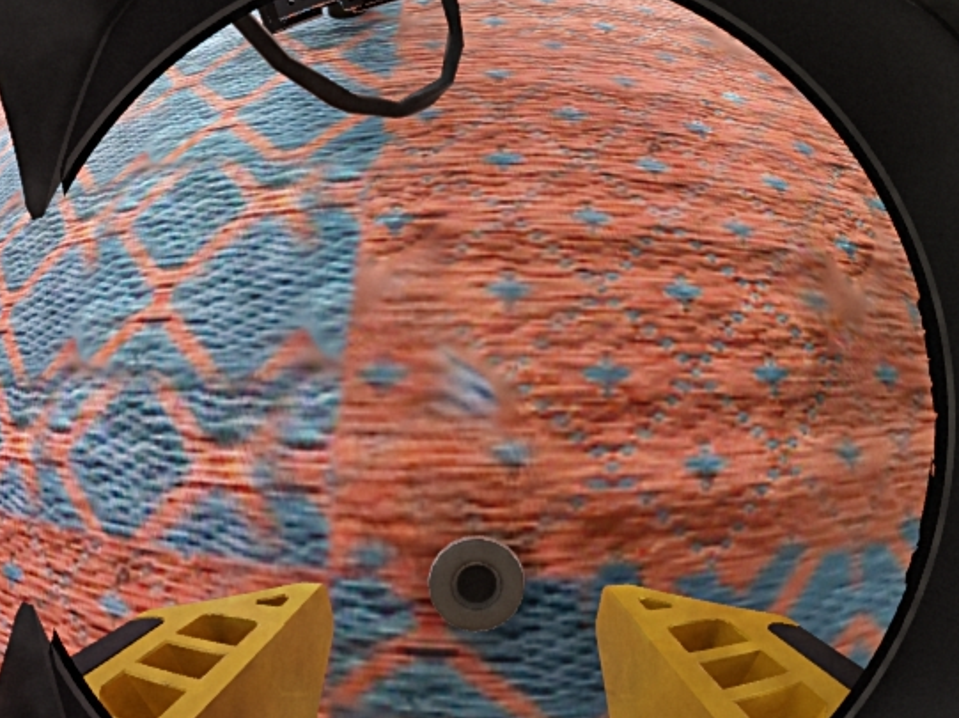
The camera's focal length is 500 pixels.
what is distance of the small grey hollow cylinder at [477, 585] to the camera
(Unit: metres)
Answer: I'd estimate 0.119 m.
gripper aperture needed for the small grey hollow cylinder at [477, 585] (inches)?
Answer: 0.9 in
